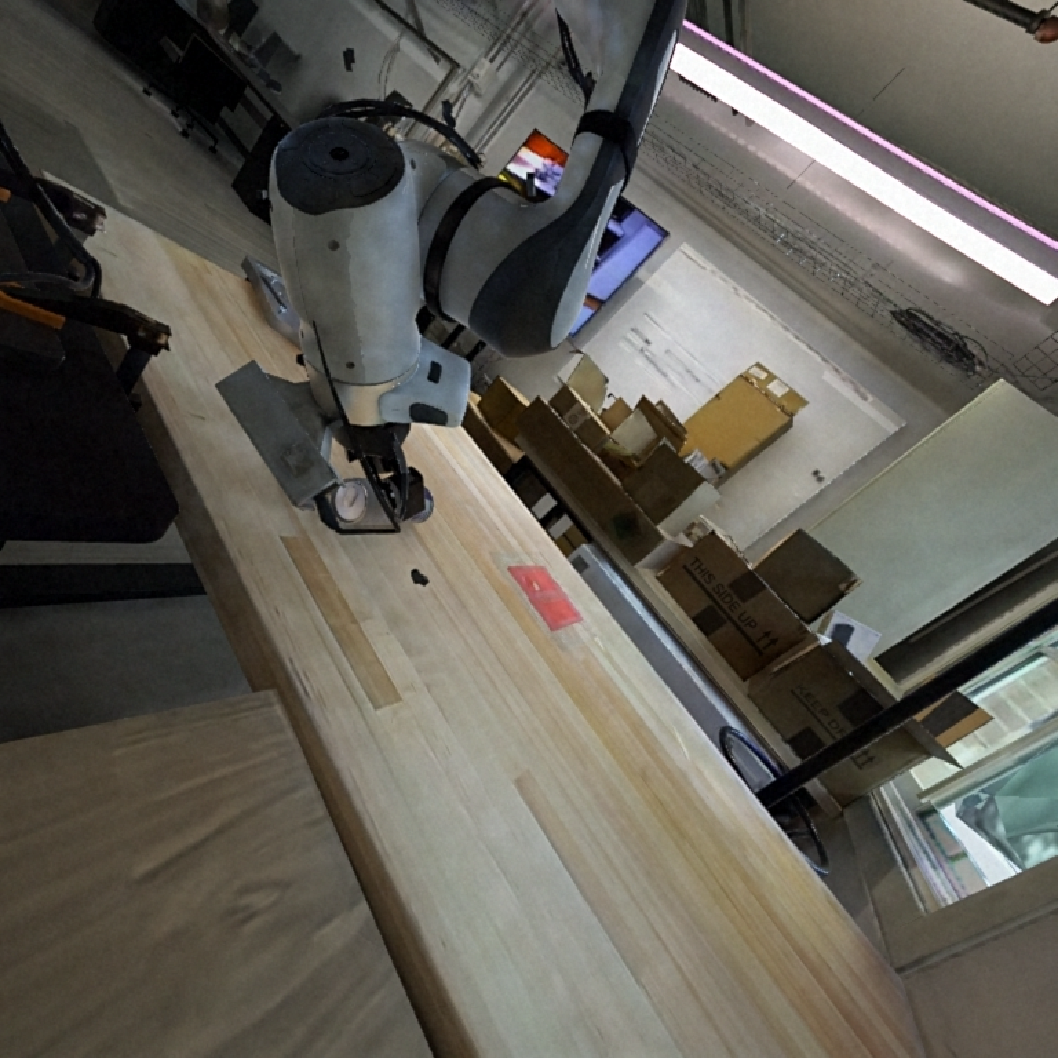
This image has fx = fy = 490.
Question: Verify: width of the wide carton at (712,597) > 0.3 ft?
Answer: yes

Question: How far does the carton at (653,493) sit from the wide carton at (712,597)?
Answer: about 1.3 ft

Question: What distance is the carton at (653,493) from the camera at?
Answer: about 5.0 ft

